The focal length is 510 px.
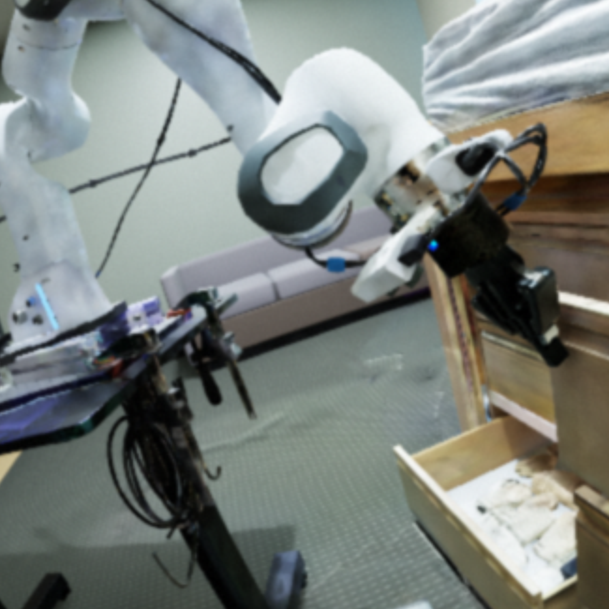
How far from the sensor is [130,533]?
1649 mm

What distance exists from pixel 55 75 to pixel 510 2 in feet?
2.179

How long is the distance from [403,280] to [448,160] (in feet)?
0.377

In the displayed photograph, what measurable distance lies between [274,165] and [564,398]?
0.354 m

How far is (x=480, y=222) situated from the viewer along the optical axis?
0.405 metres

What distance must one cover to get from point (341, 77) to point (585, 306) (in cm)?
28.5

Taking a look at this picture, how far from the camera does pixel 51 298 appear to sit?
72.3 centimetres

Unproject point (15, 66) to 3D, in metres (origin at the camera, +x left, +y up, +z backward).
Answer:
(0.410, 0.339, -0.595)

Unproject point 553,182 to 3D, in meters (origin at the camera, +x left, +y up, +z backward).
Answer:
(-0.677, 0.357, -1.283)

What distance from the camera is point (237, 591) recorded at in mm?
840

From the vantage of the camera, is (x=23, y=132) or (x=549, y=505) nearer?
(x=23, y=132)

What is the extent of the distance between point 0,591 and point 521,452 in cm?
188.0

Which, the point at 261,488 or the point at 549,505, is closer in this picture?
the point at 549,505

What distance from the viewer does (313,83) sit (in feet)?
1.348

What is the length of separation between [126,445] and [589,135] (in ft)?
2.402

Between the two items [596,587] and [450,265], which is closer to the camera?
[450,265]

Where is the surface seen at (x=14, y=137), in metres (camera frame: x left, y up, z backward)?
(0.449, 0.263, -0.680)

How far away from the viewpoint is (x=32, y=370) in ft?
2.458

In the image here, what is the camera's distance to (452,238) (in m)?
0.410

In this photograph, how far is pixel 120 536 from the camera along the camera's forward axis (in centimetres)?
164.0

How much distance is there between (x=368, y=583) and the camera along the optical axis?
109.4 centimetres

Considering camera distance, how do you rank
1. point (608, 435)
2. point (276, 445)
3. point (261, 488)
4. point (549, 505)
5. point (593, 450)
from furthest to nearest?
point (276, 445)
point (261, 488)
point (549, 505)
point (593, 450)
point (608, 435)

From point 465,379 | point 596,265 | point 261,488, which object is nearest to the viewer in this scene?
point 596,265
